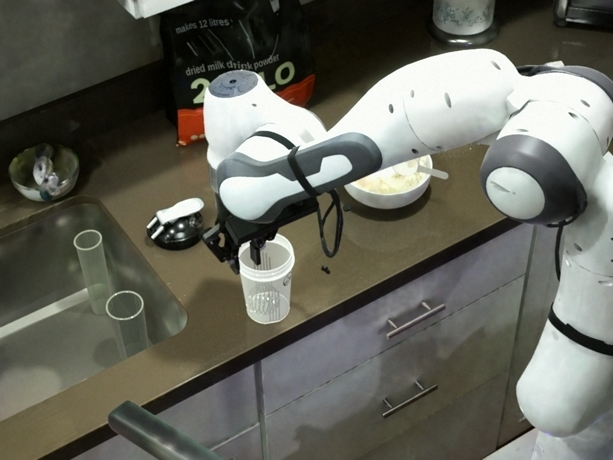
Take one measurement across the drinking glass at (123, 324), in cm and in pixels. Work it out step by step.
Actual size ~ 6.1 cm
Opposite edges: (112, 328), (145, 318)
Size in pixels = sqrt((145 - 112)**2 + (328 - 318)**2) = 34 px
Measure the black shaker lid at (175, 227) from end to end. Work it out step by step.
Actual size ~ 10.0 cm
Opposite edges: (151, 238), (202, 217)
Size in pixels = sqrt((202 - 151)**2 + (238 - 217)**2) = 55 px
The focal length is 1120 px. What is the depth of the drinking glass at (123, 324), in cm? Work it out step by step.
Distance = focal length * actual size / size in pixels = 1120 * 6.1 / 34 = 200.9 cm
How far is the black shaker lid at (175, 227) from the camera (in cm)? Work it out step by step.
Distance = focal length * actual size / size in pixels = 1120 * 10.0 / 55 = 203.6 cm
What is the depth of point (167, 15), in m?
1.979
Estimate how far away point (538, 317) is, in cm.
231.6
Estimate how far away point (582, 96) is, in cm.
123.2
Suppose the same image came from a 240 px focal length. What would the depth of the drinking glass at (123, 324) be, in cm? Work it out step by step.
Distance = focal length * actual size / size in pixels = 240 * 6.1 / 34 = 43.1 cm
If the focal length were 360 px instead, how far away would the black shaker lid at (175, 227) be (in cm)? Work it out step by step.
Distance = focal length * actual size / size in pixels = 360 * 10.0 / 55 = 65.5 cm
